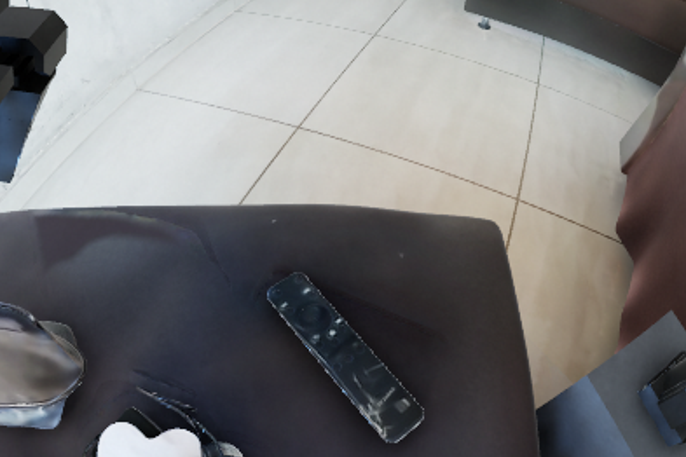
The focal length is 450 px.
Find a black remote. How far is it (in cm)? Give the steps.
Position in the image: (346, 346)
Edges: (327, 371), (362, 340)
Apparent size = sqrt((362 - 327)^2 + (371 - 340)^2) = 47 px
Physical size ≈ 3.4 cm
Depth = focal length * physical size / apparent size = 450 * 3.4 / 47 = 32.6 cm
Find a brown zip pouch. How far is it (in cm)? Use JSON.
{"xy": [20, 384], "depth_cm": 25.8}
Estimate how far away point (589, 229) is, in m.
0.990
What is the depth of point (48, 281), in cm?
37.2
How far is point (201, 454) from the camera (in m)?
0.269
